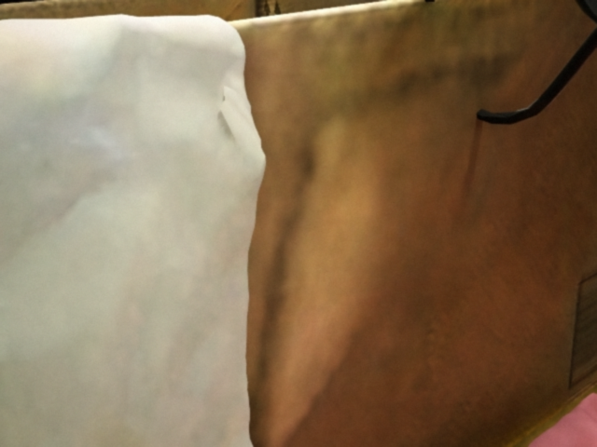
Q: Pixel (575, 84) is how far from pixel (309, 101) in centimetres? Roughly is fine.
A: 18 centimetres
Q: Pixel (411, 175) is how far from pixel (264, 274) in centimetres? Roughly is fine.
A: 8 centimetres
Q: Pixel (547, 343) is how far from pixel (361, 119) in centimetres? Roughly is fine.
A: 22 centimetres
Q: Which object lies further away from the lens, pixel (264, 274) or pixel (547, 343)?
A: pixel (547, 343)
Q: I'm trying to figure out if pixel (411, 175) or pixel (235, 57) is closer to the camera. Which?
A: pixel (235, 57)
Q: Where along the depth axis is pixel (361, 119), counting from the camera in centimetres? Roughly is fine.
A: 27 centimetres
Q: pixel (309, 101) further from lens than pixel (575, 84)
A: no
